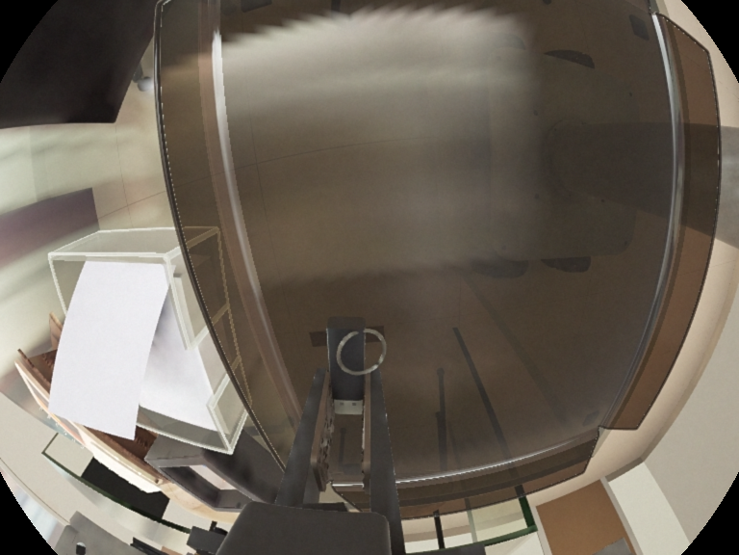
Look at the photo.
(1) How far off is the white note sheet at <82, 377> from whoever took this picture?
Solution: Close to 6.8 cm.
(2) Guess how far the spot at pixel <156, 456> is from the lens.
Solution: 13.3 cm, roughly.
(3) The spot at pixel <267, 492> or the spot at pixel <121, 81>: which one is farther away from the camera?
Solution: I'd go with the spot at pixel <267, 492>.
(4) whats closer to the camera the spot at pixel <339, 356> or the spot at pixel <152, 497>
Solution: The spot at pixel <339, 356> is closer.
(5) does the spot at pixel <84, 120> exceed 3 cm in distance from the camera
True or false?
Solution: true
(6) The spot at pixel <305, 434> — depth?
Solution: Close to 8.4 cm.
